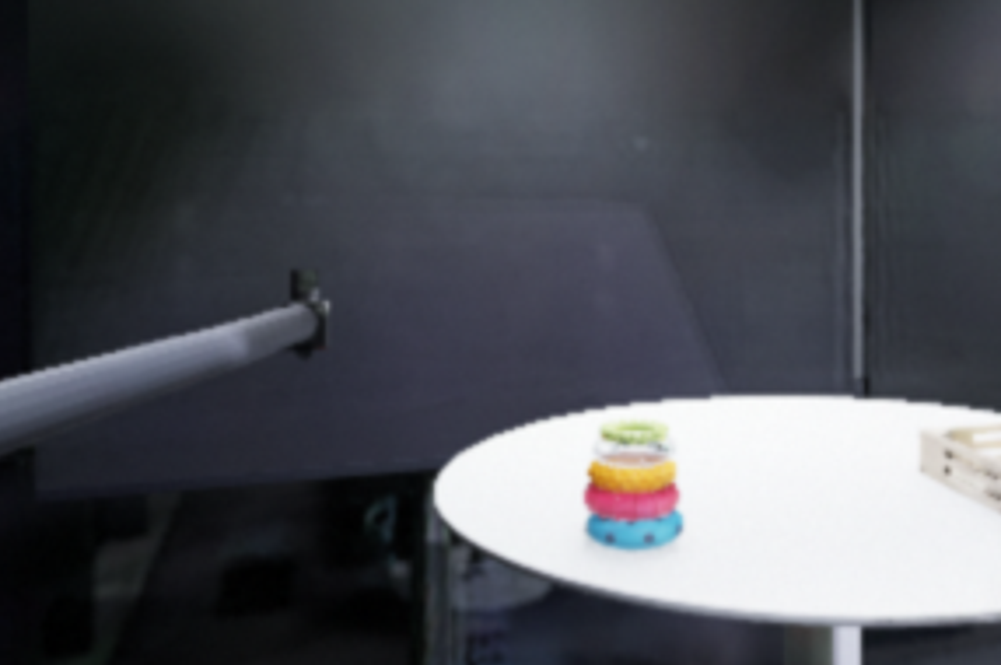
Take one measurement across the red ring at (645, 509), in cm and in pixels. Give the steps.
True span: about 9.0 cm
Edges: (585, 502), (678, 502)
Span in pixels = 678 - 585 = 93 px
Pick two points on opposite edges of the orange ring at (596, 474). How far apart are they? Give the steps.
True span: about 8.5 cm
Edges: (588, 479), (675, 475)
Span in pixels = sqrt((675 - 588)^2 + (479 - 475)^2) = 87 px
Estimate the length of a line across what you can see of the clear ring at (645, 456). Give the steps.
True span: about 8.0 cm
Edges: (592, 453), (675, 453)
Span in pixels = 675 - 592 = 83 px
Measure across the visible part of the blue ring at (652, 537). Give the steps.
True span: about 9.0 cm
Edges: (588, 534), (681, 530)
Span in pixels = sqrt((681 - 588)^2 + (534 - 530)^2) = 93 px
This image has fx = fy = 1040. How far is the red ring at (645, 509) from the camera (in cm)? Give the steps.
Depth = focal length * true span / span in pixels = 1040 * 9.0 / 93 = 100.6 cm
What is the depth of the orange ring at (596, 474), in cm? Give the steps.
Depth = focal length * true span / span in pixels = 1040 * 8.5 / 87 = 101.6 cm
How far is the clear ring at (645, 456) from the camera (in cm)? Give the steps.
Depth = focal length * true span / span in pixels = 1040 * 8.0 / 83 = 100.2 cm
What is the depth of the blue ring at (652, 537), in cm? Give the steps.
Depth = focal length * true span / span in pixels = 1040 * 9.0 / 93 = 100.6 cm
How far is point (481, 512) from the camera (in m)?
1.120
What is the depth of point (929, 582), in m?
0.905
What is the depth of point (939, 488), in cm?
119.4
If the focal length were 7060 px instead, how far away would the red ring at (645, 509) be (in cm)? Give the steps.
Depth = focal length * true span / span in pixels = 7060 * 9.0 / 93 = 683.2 cm
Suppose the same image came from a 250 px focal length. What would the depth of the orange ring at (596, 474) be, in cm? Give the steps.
Depth = focal length * true span / span in pixels = 250 * 8.5 / 87 = 24.4 cm
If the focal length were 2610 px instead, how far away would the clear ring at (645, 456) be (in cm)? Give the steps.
Depth = focal length * true span / span in pixels = 2610 * 8.0 / 83 = 251.6 cm
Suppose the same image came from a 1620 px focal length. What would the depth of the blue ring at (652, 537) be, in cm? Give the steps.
Depth = focal length * true span / span in pixels = 1620 * 9.0 / 93 = 156.8 cm
